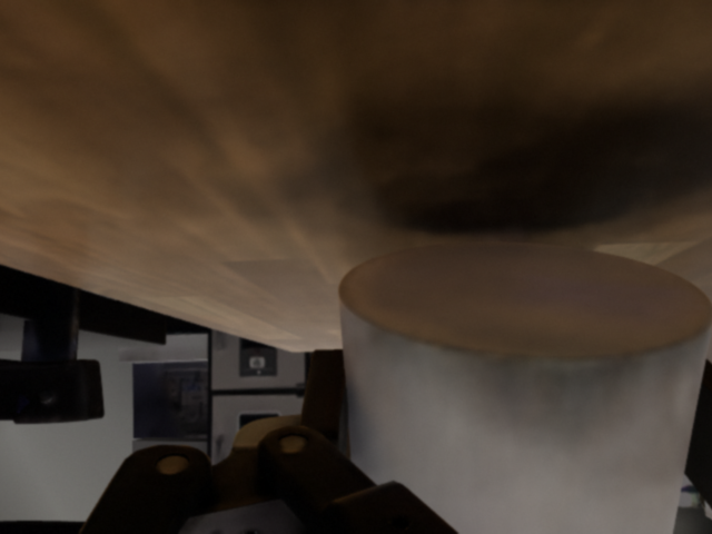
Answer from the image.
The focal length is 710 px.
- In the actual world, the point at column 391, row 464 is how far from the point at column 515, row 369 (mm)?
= 33
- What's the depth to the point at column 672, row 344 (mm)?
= 117
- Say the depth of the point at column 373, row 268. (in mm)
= 157
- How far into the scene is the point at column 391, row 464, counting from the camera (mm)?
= 131
